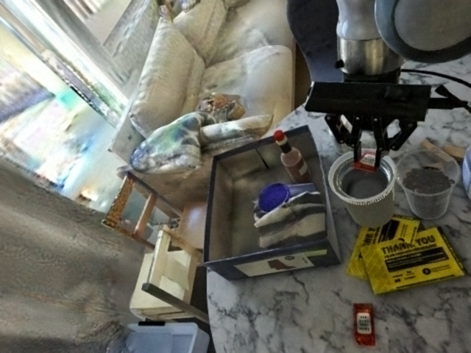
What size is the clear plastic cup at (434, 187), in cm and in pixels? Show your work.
Physical span: about 13.2 cm
Edges: (416, 150), (446, 210)
Span in pixels = sqrt((446 - 416)^2 + (210 - 150)^2) = 67 px
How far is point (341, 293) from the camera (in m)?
0.611
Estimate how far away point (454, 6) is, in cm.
23.5
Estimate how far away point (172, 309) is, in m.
1.330
